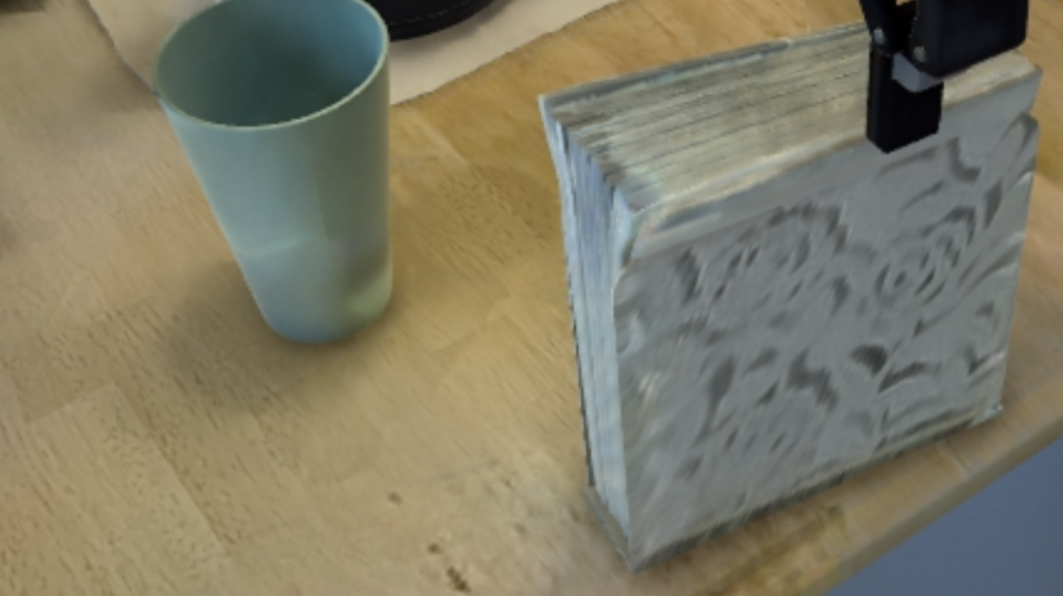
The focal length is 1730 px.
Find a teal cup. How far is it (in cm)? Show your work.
Pixel: (244, 122)
Opposite edges: (191, 165), (389, 162)
Size in the image = sqrt((389 - 191)^2 + (165 - 162)^2) = 198 px
Actual size: about 7.3 cm
Distance = focal length * actual size / size in the image = 1730 * 7.3 / 198 = 63.8 cm
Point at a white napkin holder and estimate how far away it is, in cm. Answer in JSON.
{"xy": [743, 430], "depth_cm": 57.9}
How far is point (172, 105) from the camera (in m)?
0.612
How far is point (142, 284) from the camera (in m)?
0.728
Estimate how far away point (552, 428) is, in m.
0.654
